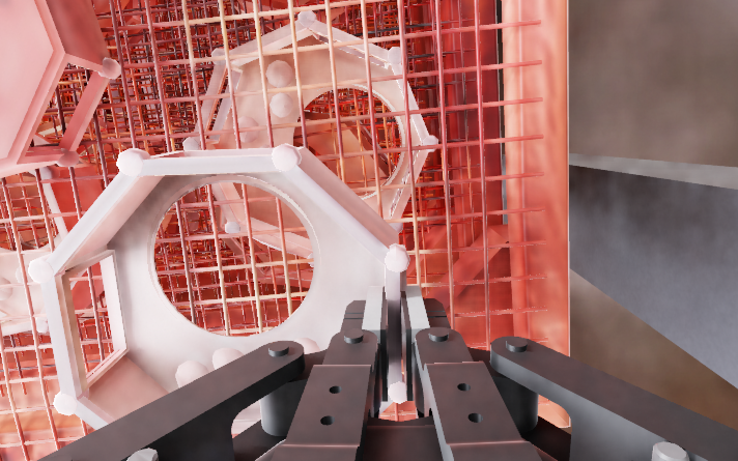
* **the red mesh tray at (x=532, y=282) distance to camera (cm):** 21.5
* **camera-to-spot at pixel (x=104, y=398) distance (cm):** 16.1
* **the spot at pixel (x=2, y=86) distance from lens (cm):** 17.0
